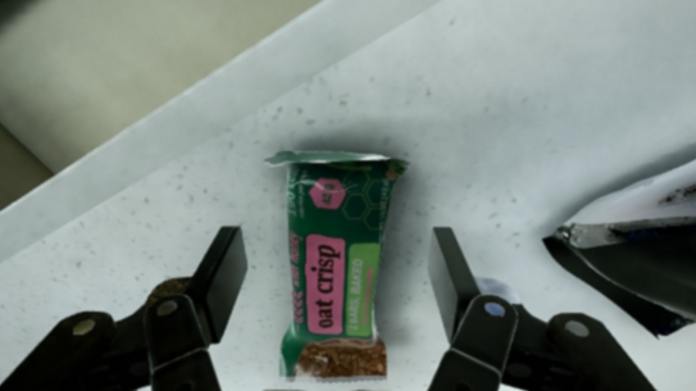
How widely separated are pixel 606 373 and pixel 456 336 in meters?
0.032

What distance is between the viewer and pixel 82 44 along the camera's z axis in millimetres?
286

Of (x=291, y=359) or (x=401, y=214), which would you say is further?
(x=291, y=359)

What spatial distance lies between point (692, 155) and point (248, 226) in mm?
193

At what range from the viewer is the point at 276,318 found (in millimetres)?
198

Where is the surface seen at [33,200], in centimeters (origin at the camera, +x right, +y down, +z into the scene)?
(-14.5, 0.2, 16.4)

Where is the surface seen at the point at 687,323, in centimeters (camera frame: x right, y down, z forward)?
(17.4, 6.6, 17.9)

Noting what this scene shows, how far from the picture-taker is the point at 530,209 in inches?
6.26

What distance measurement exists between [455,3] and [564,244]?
0.365 ft

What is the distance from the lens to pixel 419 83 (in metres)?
0.134

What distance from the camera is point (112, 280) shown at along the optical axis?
18.7 cm

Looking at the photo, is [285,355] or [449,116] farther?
[285,355]

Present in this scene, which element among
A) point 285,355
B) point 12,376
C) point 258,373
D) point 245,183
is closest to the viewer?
point 12,376

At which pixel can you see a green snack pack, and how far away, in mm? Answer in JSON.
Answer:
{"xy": [321, 264], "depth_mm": 150}

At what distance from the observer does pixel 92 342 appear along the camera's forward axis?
0.277ft

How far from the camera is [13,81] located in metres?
0.302

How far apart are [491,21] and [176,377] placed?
0.456ft

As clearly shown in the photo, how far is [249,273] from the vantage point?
7.18 inches
